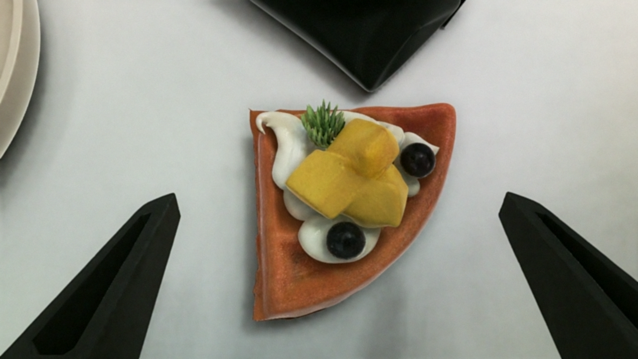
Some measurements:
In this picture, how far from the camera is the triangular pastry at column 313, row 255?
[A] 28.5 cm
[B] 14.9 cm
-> B
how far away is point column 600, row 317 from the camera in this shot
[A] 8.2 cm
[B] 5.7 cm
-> A
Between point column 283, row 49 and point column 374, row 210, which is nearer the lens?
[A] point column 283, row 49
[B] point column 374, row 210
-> B
